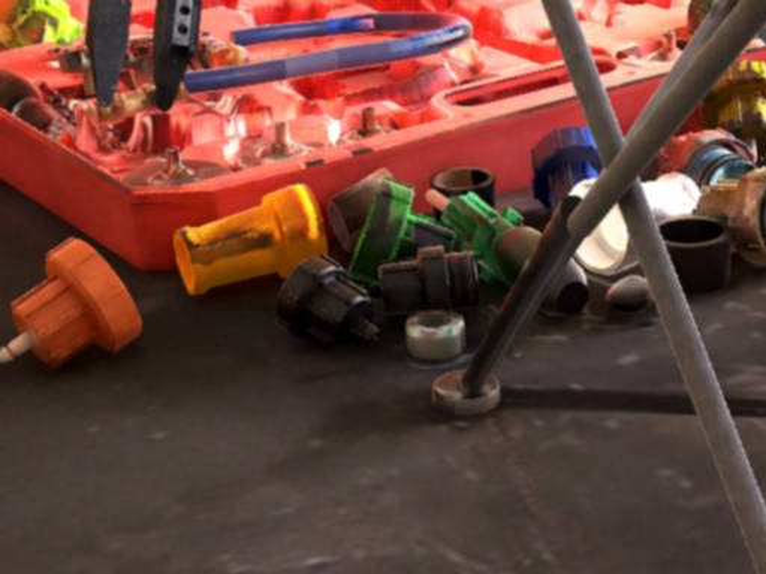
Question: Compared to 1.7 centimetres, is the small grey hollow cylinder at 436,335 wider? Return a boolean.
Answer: true

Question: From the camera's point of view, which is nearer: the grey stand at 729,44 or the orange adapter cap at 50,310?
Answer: the grey stand

